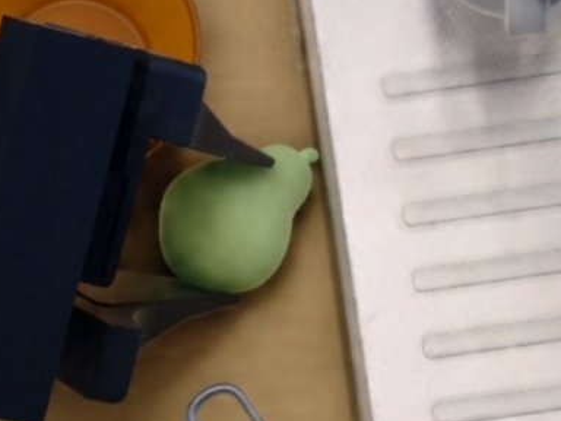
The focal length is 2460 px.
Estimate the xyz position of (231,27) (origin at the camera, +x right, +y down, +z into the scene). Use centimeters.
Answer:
(-1.5, -5.8, 77.8)

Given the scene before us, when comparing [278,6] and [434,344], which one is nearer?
[434,344]

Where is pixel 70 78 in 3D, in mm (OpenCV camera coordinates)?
(-48, -30, 559)

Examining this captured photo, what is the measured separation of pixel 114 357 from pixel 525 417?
0.110 meters

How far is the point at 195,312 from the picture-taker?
709mm

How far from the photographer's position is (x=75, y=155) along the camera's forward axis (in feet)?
1.845

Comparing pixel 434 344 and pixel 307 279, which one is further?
pixel 307 279

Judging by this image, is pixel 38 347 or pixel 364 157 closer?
pixel 38 347

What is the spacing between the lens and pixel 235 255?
0.722 metres

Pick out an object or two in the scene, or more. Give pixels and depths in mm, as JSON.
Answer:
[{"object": "green pear", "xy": [218, 225], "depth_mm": 719}]

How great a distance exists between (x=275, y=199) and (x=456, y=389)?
105 millimetres

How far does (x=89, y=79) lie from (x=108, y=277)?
0.077 m

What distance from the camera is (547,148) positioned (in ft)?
2.188

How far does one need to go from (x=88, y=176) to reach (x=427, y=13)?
0.147m

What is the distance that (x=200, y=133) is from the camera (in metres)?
0.680

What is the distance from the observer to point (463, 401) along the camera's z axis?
650 millimetres

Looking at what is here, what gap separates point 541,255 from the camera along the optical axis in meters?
0.659

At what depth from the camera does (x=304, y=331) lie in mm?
751
